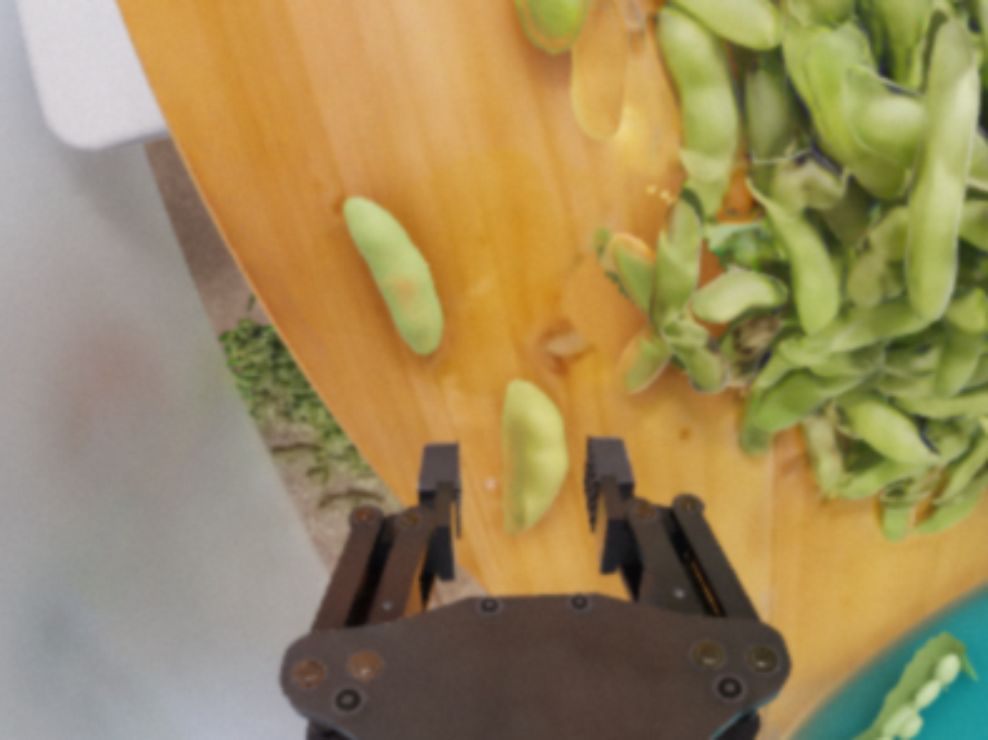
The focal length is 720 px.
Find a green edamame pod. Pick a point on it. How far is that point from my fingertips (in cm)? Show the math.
Where the fingertips would meet: pixel (522, 460), depth: about 18.1 cm
Green edamame pod: pixel (540, 465), depth: about 19.8 cm
Ahead = object depth - fingertip depth = 19.8 - 18.1 = 1.7 cm
Right of the fingertips: about 0.5 cm
Down from the fingertips: about 0.3 cm
Straight-line distance = sqrt(ahead^2 + right^2 + down^2) = sqrt(1.7^2 + 0.5^2 + 0.3^2) = 1.8 cm
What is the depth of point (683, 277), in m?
0.155
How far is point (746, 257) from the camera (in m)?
0.167
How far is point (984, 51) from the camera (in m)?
0.101
